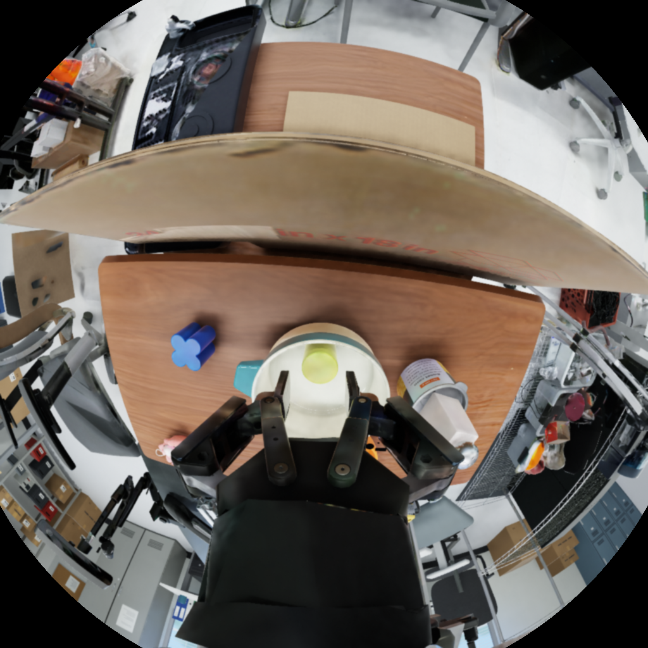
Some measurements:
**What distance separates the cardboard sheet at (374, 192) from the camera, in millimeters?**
Approximately 109 millimeters.

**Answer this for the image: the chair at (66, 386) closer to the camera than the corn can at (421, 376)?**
No

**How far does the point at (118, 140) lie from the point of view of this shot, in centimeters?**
The depth is 74.3 centimeters.

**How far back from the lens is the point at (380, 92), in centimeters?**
27.2 centimeters or so.

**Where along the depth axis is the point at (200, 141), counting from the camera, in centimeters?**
I'd estimate 6.7 centimeters.

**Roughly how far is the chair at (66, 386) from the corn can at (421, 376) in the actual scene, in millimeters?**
I'd say 1164 millimeters.

